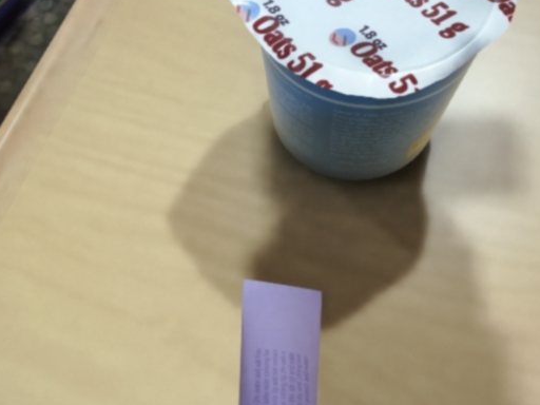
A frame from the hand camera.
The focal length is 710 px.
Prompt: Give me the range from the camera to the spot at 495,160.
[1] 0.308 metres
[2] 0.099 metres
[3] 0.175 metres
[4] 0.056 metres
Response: 1

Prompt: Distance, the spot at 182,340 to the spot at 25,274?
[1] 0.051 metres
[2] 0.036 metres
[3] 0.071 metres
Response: 3

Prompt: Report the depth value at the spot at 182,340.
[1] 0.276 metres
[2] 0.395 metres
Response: 1

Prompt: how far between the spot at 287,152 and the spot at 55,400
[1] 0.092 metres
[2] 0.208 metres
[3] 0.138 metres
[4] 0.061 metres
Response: 3

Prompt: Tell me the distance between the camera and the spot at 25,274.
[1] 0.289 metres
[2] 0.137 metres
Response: 1

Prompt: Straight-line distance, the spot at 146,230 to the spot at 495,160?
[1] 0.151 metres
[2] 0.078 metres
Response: 1

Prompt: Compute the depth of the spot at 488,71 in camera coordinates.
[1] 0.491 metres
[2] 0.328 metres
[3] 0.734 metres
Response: 2

